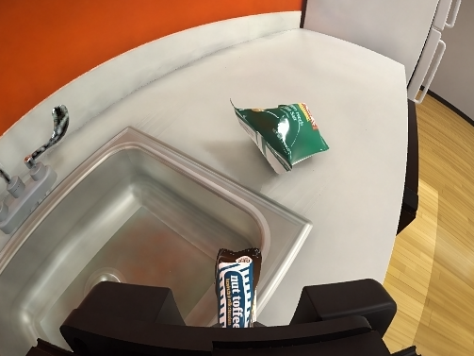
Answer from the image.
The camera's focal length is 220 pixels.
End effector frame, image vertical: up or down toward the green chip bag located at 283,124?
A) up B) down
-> A
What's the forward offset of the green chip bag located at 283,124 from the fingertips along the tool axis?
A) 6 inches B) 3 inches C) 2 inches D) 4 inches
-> A
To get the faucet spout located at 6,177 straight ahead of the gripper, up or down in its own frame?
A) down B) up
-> B
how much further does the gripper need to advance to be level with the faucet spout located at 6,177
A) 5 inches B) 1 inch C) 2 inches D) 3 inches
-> A
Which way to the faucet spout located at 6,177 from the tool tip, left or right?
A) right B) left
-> B
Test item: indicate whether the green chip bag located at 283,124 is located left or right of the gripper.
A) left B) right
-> B
